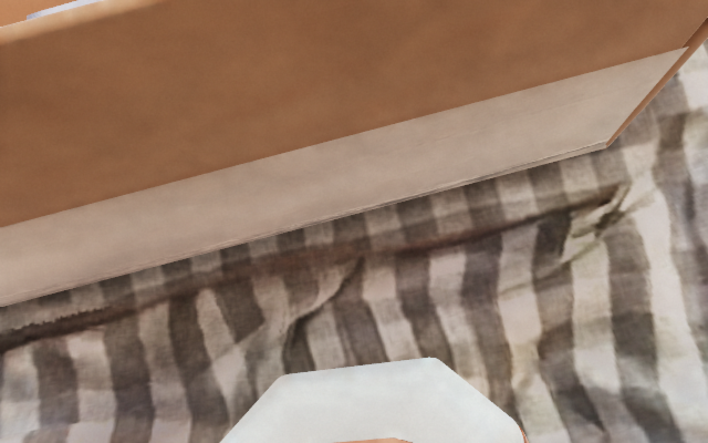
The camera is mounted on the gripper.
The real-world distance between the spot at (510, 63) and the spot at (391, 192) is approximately 0.06 metres.
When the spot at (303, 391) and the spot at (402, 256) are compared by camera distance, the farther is the spot at (402, 256).
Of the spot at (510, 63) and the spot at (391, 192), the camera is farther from the spot at (391, 192).
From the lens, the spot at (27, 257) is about 0.14 metres away.
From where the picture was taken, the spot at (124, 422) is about 0.16 metres away.
